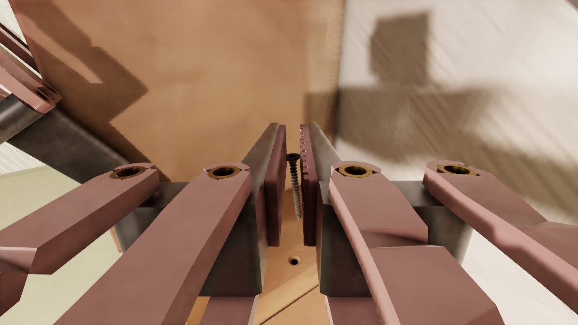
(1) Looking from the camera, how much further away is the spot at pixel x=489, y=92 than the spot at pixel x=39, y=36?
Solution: 2.2cm
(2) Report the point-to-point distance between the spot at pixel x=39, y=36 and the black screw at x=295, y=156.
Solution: 11.6cm
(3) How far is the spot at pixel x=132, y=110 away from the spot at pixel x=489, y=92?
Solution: 18.2cm
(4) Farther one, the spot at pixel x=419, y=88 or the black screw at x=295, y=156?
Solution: the spot at pixel x=419, y=88
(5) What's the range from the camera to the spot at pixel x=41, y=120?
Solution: 9.9cm
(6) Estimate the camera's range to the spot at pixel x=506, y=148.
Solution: 12.1cm
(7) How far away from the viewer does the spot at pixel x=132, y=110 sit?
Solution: 12.6cm
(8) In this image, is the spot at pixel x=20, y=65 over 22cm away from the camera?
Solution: no
